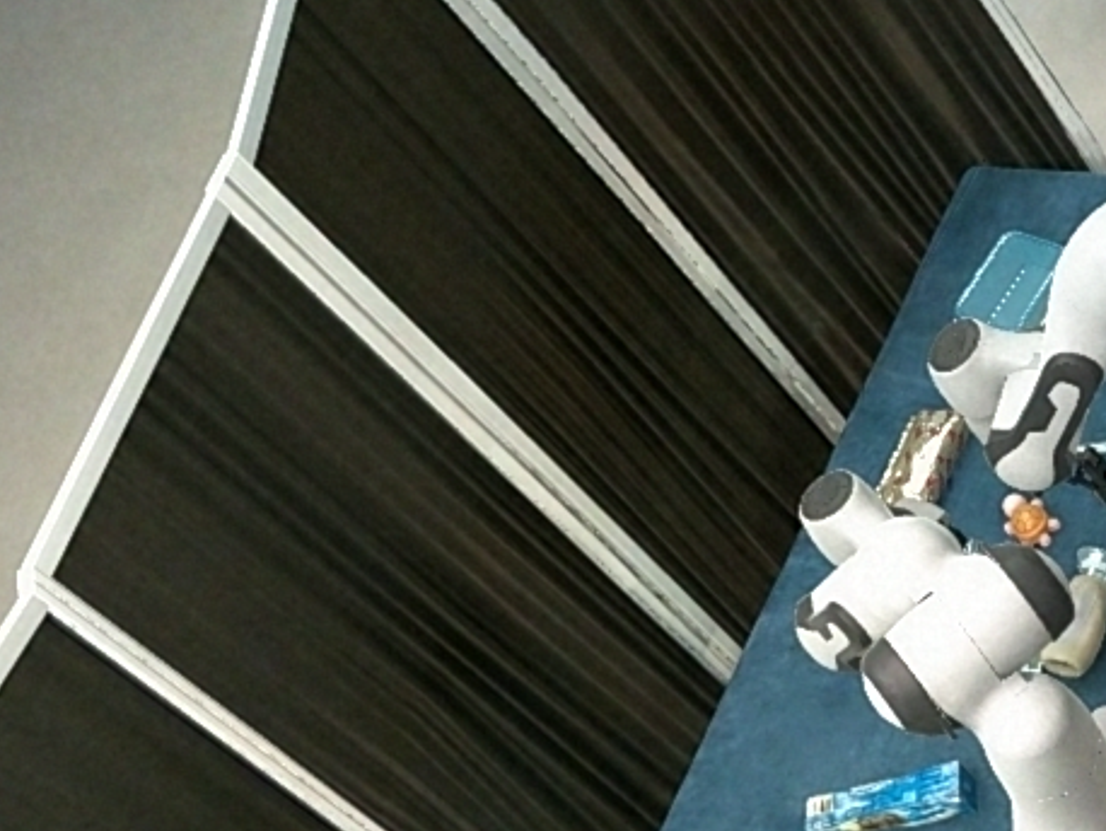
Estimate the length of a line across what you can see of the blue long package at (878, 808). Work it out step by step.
Physical span ~ 21.1 cm
Edge pixels: (807, 826), (975, 784)
Span in pixels = sqrt((975 - 807)**2 + (826 - 784)**2) = 173 px
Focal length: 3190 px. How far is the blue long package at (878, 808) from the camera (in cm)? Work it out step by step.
Depth = focal length * physical span / span in pixels = 3190 * 21.1 / 173 = 389.1 cm
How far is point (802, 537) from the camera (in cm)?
413.0
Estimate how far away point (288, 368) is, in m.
3.522
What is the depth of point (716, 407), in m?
4.273
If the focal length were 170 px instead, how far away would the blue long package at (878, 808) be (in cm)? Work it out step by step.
Depth = focal length * physical span / span in pixels = 170 * 21.1 / 173 = 20.7 cm
